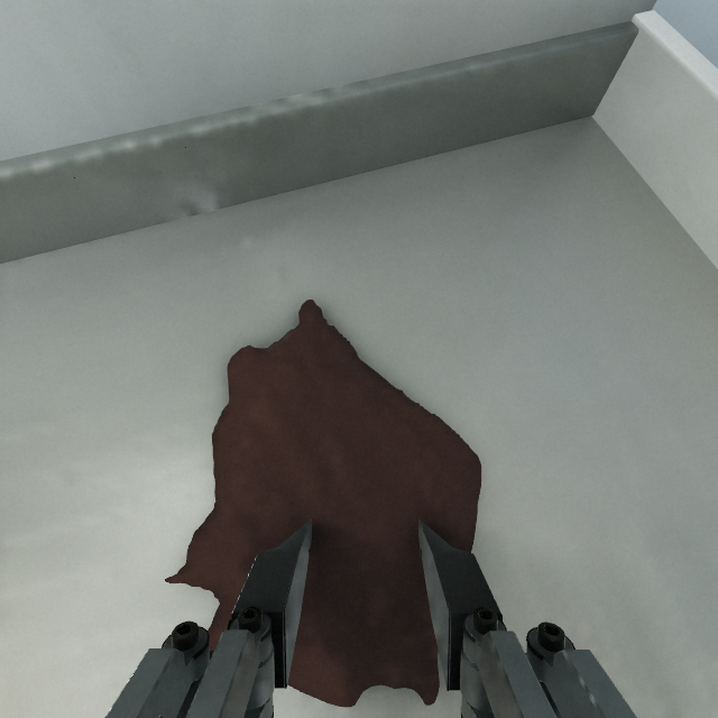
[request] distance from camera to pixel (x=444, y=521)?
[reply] Roughly 0.159 m.
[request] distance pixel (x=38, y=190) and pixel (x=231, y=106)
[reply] Roughly 0.098 m.
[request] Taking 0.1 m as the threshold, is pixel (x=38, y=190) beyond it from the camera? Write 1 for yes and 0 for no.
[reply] 1
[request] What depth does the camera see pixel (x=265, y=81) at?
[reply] Roughly 0.188 m.
